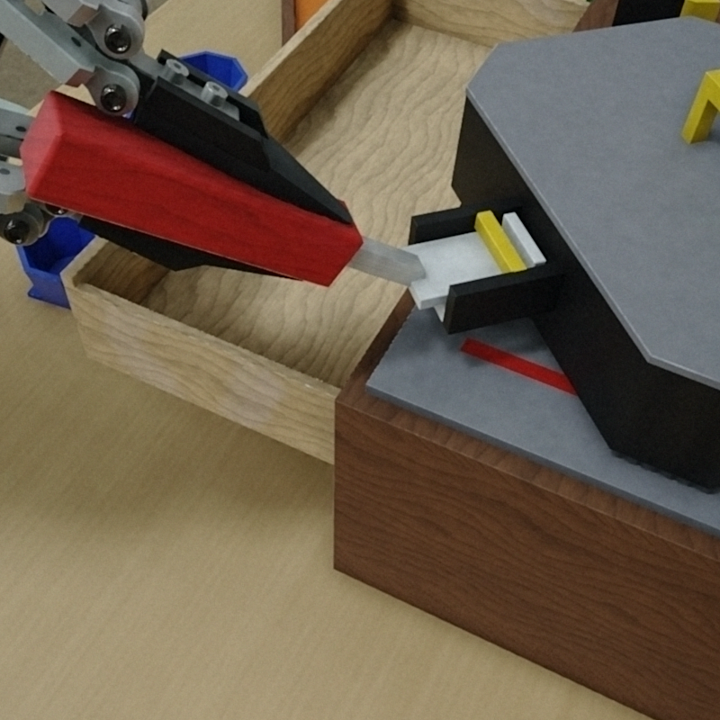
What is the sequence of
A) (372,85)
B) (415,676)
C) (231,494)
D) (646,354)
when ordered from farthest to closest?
1. (372,85)
2. (231,494)
3. (415,676)
4. (646,354)

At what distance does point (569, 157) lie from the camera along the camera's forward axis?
274 millimetres

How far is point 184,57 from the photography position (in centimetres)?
53.2

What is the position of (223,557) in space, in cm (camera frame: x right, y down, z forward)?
(-5.4, 7.8, 36.6)

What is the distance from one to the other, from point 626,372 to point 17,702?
241 mm

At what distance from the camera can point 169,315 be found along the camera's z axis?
1.178 feet

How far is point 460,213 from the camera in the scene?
0.893ft

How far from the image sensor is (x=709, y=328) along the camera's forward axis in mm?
233

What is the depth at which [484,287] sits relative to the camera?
9.97 inches

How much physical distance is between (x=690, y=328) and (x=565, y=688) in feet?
0.541

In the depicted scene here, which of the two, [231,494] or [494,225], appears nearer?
[494,225]

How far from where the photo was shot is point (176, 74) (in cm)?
20.9

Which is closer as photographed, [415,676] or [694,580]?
[694,580]

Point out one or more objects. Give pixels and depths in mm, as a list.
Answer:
- pan (713,423): 233 mm
- lid (619,130): 284 mm

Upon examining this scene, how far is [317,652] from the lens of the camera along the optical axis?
0.343 m

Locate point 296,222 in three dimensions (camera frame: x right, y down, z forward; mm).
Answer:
(-15, -33, 224)

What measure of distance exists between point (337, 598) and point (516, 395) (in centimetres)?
12.8

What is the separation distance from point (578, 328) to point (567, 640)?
0.120 meters
